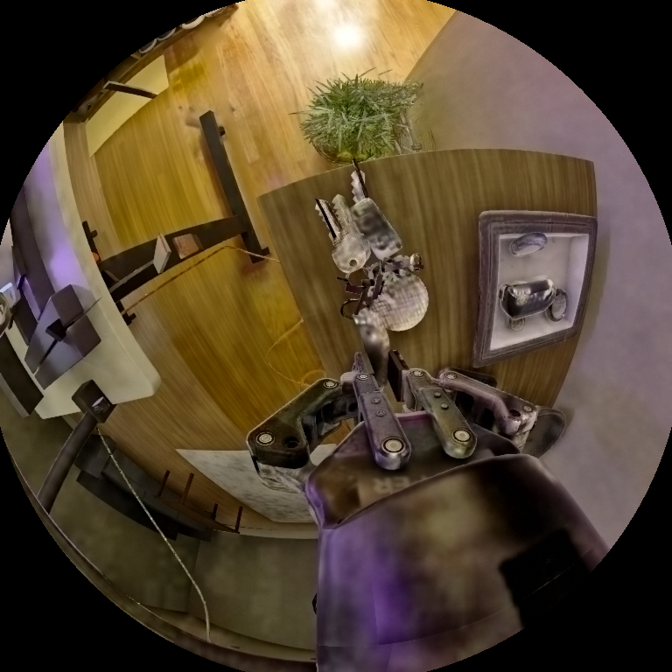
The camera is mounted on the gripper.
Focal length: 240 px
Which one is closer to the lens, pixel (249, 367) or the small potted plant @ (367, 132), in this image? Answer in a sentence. Out of pixel (249, 367) and the small potted plant @ (367, 132), closest to the camera is the small potted plant @ (367, 132).
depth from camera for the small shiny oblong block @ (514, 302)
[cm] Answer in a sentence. The camera sees the small shiny oblong block @ (514, 302) at a depth of 17.2 centimeters.
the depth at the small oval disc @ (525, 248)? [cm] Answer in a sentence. The camera is separated from the small oval disc @ (525, 248) by 14.1 centimeters.
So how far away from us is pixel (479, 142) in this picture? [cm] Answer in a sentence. The estimated depth of pixel (479, 142) from the camera is 28.6 centimeters.
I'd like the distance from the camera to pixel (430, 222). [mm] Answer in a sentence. Seen from the camera, pixel (430, 222) lies at a depth of 159 millimeters.
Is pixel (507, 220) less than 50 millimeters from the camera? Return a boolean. False
